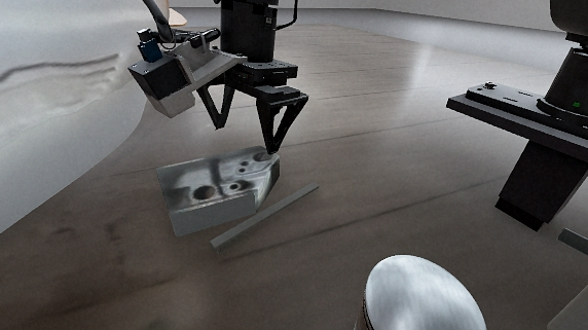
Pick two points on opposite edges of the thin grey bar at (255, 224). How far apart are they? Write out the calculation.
Physical size ≈ 13.7 cm
Edges: (214, 249), (319, 186)
Size in pixels = √((319 − 214)² + (249 − 186)²) = 122 px
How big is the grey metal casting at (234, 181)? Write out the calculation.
Physical size ≈ 13.3 cm
Edges: (165, 202), (279, 168)
Size in pixels = √((279 − 165)² + (202 − 168)²) = 119 px
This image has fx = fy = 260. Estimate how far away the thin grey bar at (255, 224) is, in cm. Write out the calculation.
Distance from the camera = focal length × physical size ÷ size in pixels = 260 × 13.7 ÷ 122 = 29.2 cm
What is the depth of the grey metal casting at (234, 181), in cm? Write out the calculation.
Distance from the camera = focal length × physical size ÷ size in pixels = 260 × 13.3 ÷ 119 = 29.1 cm
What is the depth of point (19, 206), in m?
0.253
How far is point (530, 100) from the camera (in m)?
0.296
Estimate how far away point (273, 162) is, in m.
0.331
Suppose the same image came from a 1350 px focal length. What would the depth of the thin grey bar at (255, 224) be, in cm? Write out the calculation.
Distance from the camera = focal length × physical size ÷ size in pixels = 1350 × 13.7 ÷ 122 = 151.6 cm
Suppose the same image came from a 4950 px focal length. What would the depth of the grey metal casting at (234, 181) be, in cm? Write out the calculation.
Distance from the camera = focal length × physical size ÷ size in pixels = 4950 × 13.3 ÷ 119 = 553.2 cm
